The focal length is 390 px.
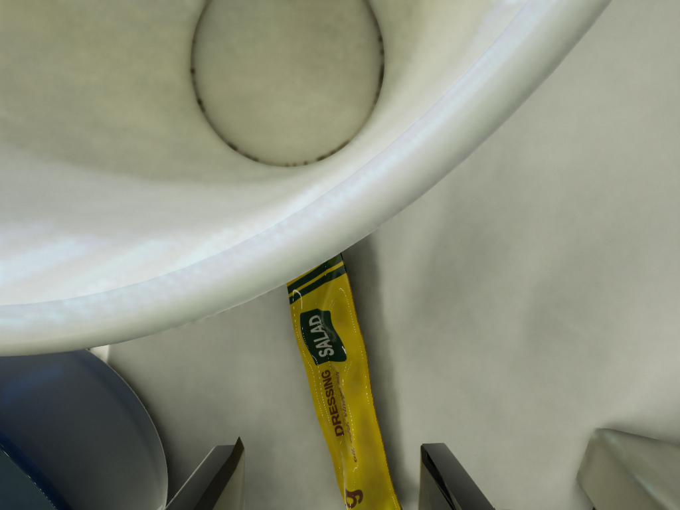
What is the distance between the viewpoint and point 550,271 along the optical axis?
0.135 meters

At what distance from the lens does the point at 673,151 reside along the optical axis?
124 mm

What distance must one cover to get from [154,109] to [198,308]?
0.303ft

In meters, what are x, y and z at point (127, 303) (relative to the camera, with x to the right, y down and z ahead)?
(-0.012, 0.003, 0.023)

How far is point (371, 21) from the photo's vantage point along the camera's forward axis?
4.46 inches

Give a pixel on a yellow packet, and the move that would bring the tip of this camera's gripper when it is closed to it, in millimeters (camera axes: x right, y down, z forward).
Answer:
(320, 334), offset (-5, -29, 43)

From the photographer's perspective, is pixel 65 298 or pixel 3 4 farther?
pixel 3 4

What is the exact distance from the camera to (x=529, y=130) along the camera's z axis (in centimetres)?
12.6

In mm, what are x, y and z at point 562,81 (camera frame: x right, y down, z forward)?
(70, -55, 123)

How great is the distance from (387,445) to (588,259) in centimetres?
10.1

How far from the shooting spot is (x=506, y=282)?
136 mm

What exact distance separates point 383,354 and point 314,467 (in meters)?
0.057

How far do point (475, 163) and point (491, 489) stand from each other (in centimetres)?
12.6

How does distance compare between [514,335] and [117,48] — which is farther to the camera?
[514,335]

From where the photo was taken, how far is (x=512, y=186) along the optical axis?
0.130 metres

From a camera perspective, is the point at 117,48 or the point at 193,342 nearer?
the point at 117,48

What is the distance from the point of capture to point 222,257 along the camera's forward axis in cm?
2.2

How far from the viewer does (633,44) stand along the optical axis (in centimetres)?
11.9
